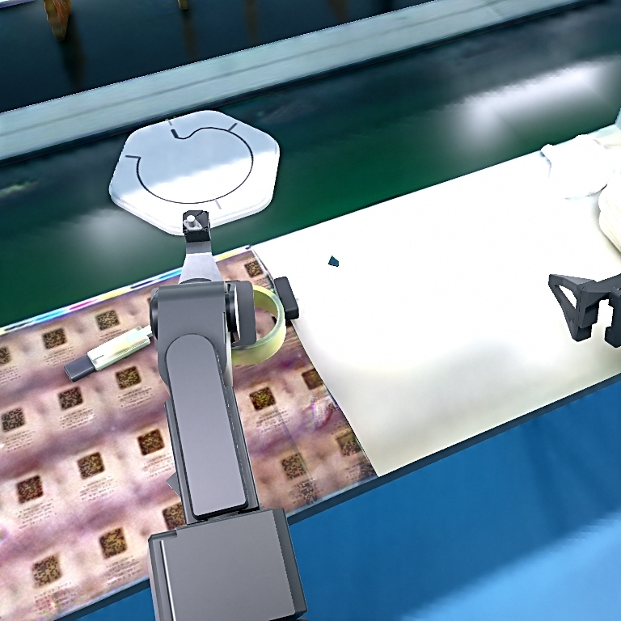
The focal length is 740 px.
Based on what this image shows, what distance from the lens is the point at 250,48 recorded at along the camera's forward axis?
1.283 m

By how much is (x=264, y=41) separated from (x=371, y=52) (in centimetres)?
19.6

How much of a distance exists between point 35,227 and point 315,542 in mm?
891

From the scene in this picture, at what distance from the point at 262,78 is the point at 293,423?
65.3 cm

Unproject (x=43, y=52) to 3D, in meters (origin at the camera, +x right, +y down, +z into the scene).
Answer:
(-0.472, -0.455, 1.304)

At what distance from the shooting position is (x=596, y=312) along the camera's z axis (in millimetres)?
742

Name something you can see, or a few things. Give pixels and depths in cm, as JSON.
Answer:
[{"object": "crumpled white cloth", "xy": [583, 162], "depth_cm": 105.1}]

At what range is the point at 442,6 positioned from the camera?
4.454 feet

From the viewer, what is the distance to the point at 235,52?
4.260 ft

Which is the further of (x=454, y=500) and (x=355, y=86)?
(x=454, y=500)

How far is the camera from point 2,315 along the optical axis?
94.6 cm

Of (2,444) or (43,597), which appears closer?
(43,597)

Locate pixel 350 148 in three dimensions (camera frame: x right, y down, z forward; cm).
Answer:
(6.2, -25.0, 113.7)

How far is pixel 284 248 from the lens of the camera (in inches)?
39.01

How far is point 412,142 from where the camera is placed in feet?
3.752

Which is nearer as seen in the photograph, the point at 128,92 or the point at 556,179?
the point at 556,179

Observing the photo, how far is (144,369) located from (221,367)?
29.4 centimetres

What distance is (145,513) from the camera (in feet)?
2.511
